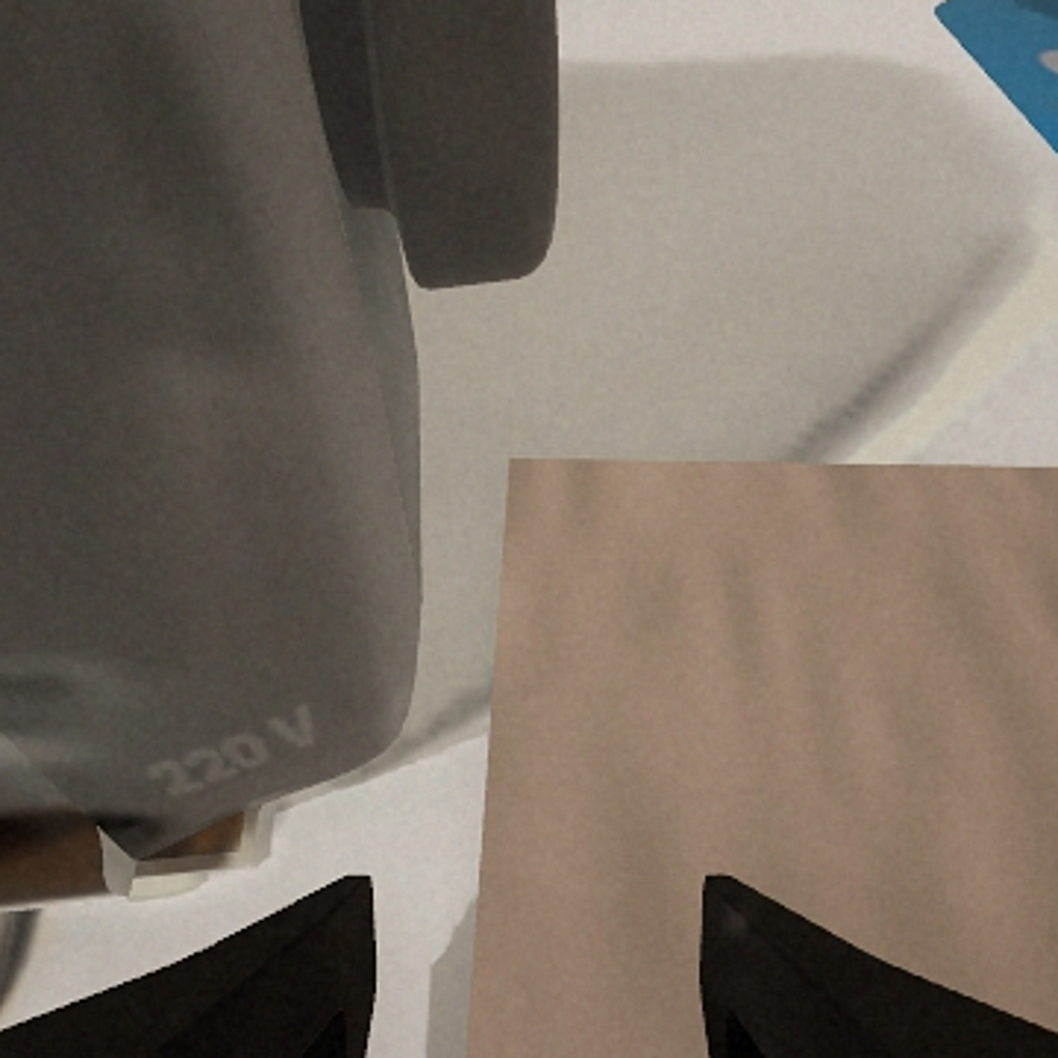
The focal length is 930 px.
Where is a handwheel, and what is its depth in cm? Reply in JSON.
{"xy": [480, 19], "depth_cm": 9.3}
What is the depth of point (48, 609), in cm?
7.9
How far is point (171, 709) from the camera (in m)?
0.095
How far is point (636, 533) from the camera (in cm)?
15.6
